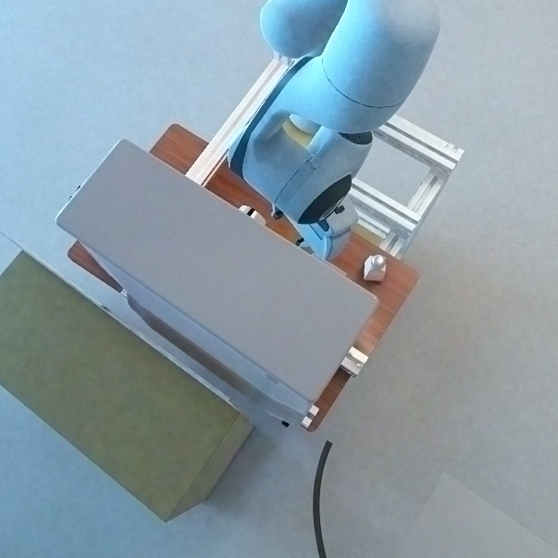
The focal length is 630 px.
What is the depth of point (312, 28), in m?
0.913
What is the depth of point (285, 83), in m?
0.782
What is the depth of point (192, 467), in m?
1.263
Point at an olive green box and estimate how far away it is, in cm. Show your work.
Location: (157, 449)
Opposite edges: (33, 412), (110, 309)
Span in pixels = √((110 - 33)² + (412 - 309)²) = 129 px
True span ≈ 26.5 cm
Depth = focal length × true span / span in pixels = 630 × 26.5 / 129 = 129.4 cm
